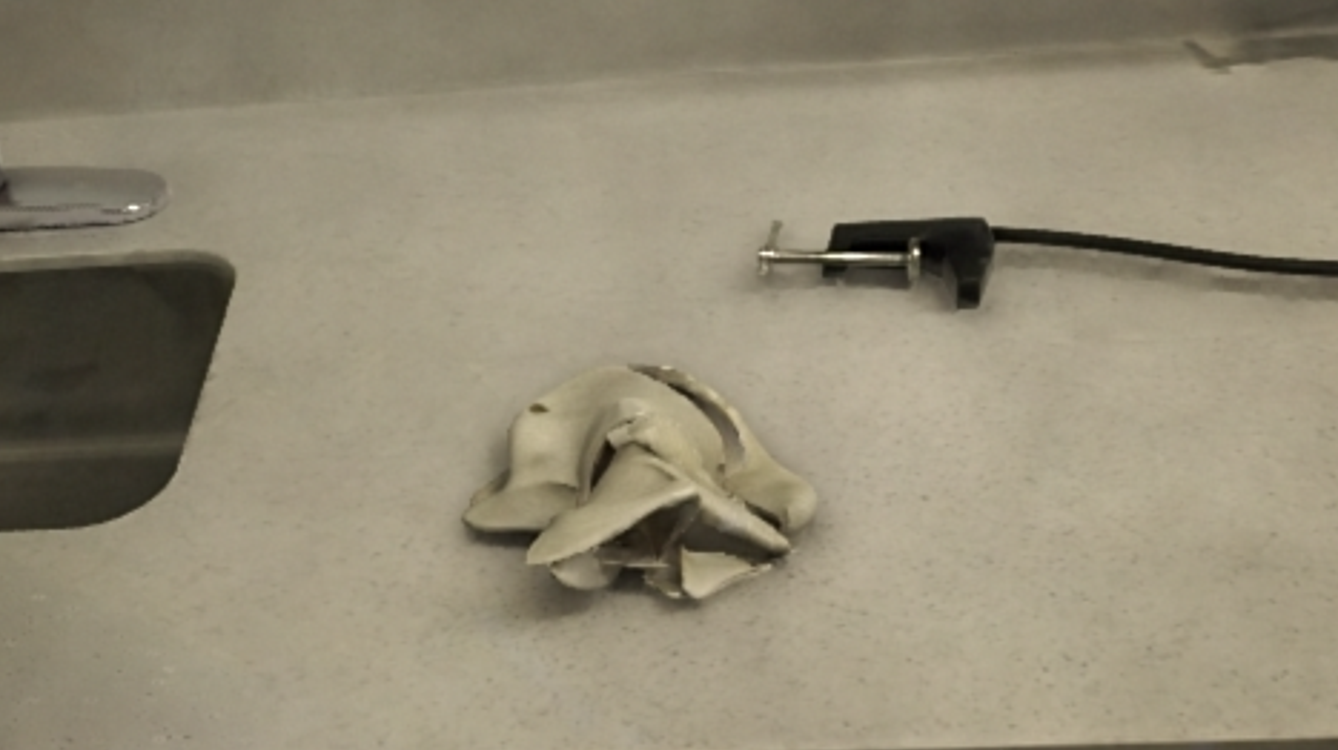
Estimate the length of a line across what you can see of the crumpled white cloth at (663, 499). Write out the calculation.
Real size ≈ 13.9 cm
Edge pixels: (512, 418), (773, 558)
Size in pixels = √((773 − 512)² + (558 − 418)²) = 296 px
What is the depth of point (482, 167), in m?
1.086
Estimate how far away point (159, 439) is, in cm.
110.0
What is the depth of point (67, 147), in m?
1.180
